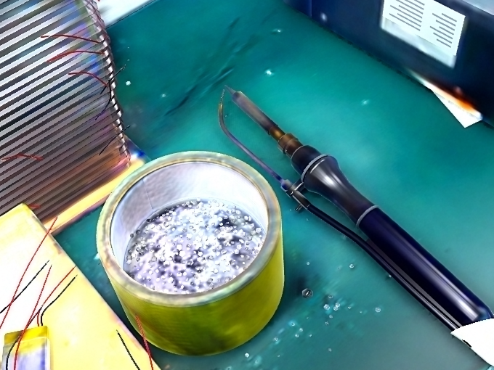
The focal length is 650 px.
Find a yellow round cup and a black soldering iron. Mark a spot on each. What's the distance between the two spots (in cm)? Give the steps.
Yellow round cup: at (226, 322), depth: about 29.6 cm
Black soldering iron: at (428, 286), depth: about 31.7 cm
Offset in the image plane: about 10.0 cm
Depth offset = 31.7 - 29.6 = 2.1 cm
Straight-line distance = sqrt(offset in the image plane^2 + depth offset^2) = sqrt(10.0^2 + 2.1^2) = 10.2 cm
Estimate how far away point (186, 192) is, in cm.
35.0
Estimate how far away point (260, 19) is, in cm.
48.1
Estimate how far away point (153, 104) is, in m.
0.43
